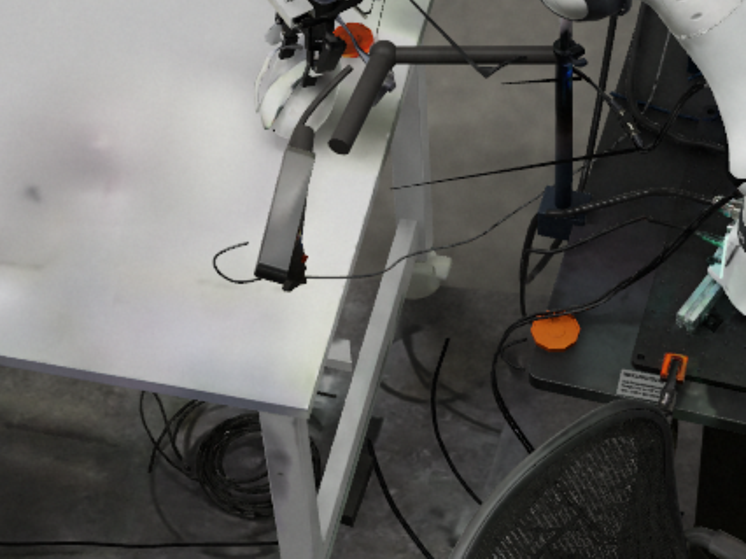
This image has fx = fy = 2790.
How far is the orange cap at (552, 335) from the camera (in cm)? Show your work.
Real span ≈ 6.1 cm
Edge pixels: (534, 339), (579, 330)
Span in the image = √((579 - 534)² + (339 - 330)²) = 46 px
Distance = focal length · real span / span in the image = 2790 · 6.1 / 46 = 370.0 cm
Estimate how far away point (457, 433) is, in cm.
449.0
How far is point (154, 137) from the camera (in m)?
3.951
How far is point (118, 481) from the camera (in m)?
4.478
